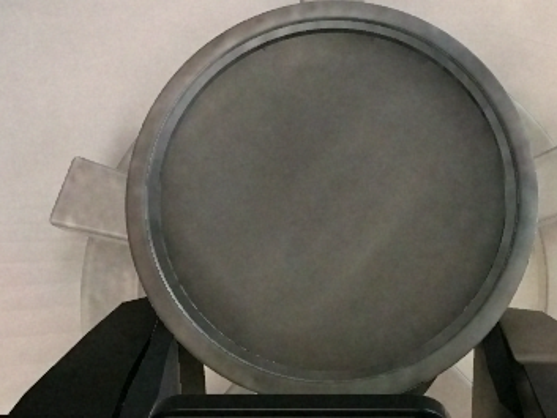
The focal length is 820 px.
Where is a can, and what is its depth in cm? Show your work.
Position in the image: (352, 155)
Edge pixels: (125, 195), (538, 199)
Size in the image = sqrt((538 - 125)^2 + (199 - 195)^2) = 413 px
Physical size ≈ 6.5 cm
Distance = focal length * physical size / size in the image = 820 * 6.5 / 413 = 12.9 cm
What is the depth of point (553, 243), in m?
0.21
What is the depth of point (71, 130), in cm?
22.4
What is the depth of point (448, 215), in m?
0.13
